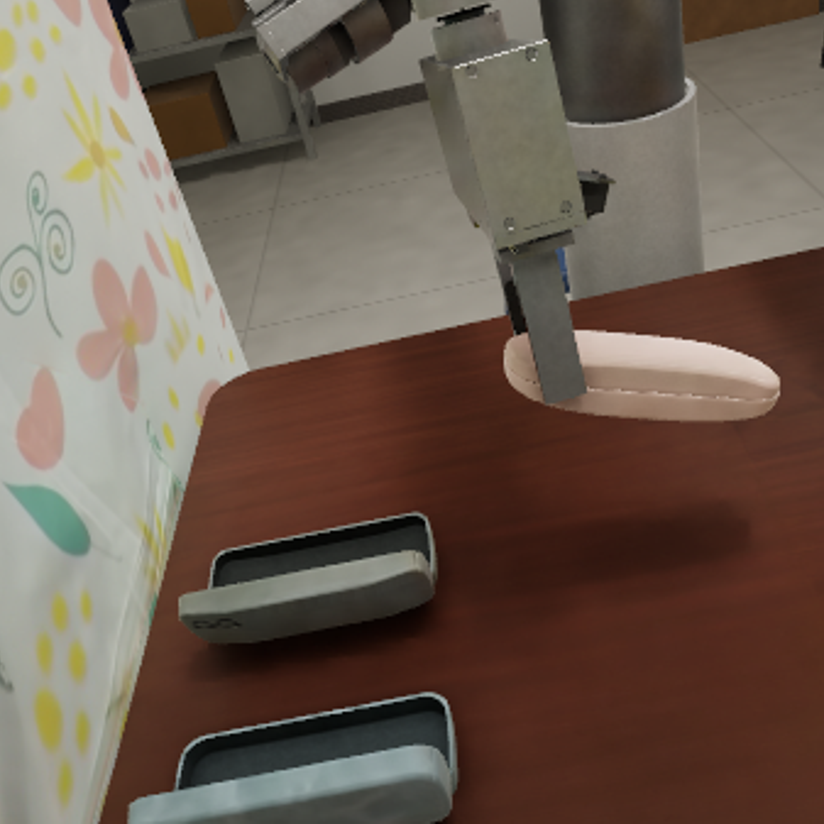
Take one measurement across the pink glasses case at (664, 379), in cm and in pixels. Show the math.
Real size ≈ 4.9 cm
Opposite edges: (661, 420), (669, 337)
Size in pixels = √((669 - 661)² + (420 - 337)²) = 83 px
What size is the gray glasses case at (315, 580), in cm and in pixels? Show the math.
Real size ≈ 17.7 cm
Opposite edges: (178, 608), (435, 557)
Size in pixels = √((435 - 178)² + (608 - 557)²) = 262 px
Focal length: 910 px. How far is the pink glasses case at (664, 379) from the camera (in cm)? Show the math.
Distance = focal length · real size / size in pixels = 910 · 4.9 / 83 = 53.7 cm
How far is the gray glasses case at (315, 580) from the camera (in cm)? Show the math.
Distance = focal length · real size / size in pixels = 910 · 17.7 / 262 = 61.5 cm
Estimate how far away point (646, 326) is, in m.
0.85
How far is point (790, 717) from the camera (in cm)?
50.4
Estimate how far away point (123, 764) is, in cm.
56.8
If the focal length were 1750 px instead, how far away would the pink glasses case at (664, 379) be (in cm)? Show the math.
Distance = focal length · real size / size in pixels = 1750 · 4.9 / 83 = 103.3 cm
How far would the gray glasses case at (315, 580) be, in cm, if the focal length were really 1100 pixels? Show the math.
Distance = focal length · real size / size in pixels = 1100 · 17.7 / 262 = 74.3 cm
